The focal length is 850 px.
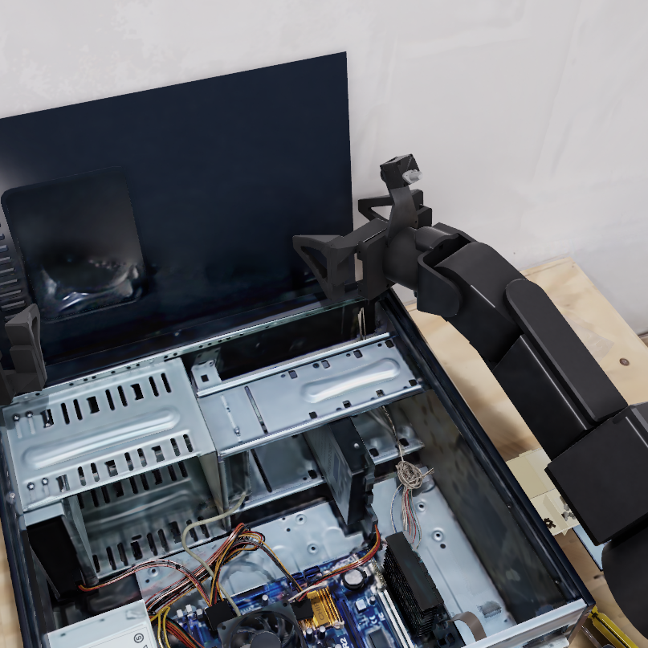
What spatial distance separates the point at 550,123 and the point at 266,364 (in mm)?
441

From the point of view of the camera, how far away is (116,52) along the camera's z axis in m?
0.733

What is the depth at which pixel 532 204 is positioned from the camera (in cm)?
109.7

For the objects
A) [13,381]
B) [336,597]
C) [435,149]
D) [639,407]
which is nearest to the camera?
[639,407]

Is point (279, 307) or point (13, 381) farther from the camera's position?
point (279, 307)

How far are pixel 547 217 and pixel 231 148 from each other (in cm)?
48.9

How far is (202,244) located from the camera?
87.2 cm

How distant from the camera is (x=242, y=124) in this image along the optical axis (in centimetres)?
81.9

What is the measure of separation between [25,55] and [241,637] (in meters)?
0.533

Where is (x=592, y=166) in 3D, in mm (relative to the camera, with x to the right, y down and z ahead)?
(344, -201, 1090)

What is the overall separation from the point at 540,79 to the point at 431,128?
13.6cm

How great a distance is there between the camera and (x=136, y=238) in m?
0.841

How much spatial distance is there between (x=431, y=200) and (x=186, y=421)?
416 millimetres

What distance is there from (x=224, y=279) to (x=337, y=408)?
19.0cm

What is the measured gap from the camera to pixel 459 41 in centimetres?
86.8

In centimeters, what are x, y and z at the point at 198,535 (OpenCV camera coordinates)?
(-13.2, 22.2, 88.4)

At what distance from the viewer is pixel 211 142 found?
0.817 m

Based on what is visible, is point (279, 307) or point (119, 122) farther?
point (279, 307)

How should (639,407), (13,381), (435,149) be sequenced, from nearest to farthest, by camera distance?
(639,407), (13,381), (435,149)

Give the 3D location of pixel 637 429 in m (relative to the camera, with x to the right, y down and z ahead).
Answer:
(0.249, 0.084, 0.670)

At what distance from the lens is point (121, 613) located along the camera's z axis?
666mm

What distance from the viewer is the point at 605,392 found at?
2.365 ft
